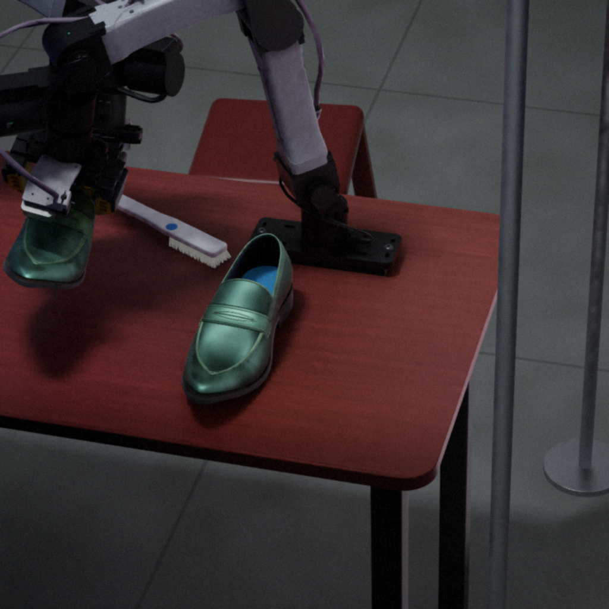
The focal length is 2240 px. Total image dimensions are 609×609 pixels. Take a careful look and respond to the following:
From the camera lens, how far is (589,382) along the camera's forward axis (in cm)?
366.5

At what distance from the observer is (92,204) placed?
9.432ft

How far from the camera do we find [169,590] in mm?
3580

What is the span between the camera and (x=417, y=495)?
3750 mm

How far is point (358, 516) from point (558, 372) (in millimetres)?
523

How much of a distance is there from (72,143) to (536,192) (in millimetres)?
1859

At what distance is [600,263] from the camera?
3.524 metres

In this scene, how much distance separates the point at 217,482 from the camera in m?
3.788

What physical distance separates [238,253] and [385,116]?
1729mm

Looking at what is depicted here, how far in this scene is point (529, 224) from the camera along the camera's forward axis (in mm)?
4383

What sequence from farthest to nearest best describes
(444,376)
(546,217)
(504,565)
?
(546,217)
(444,376)
(504,565)

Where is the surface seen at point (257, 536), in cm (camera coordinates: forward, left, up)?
(367.8, 7.7, -38.0)

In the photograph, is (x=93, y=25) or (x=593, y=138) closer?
(x=93, y=25)

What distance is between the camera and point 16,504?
3756 mm

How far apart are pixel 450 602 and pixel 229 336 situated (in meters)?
0.810

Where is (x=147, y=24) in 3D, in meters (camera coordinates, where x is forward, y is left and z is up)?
(2.707, 0.189, 0.339)

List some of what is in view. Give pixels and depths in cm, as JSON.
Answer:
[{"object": "green leather loafer", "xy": [241, 331], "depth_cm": 280.1}, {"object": "white shoe brush", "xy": [174, 226], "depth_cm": 305.4}]

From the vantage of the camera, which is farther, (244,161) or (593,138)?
(593,138)
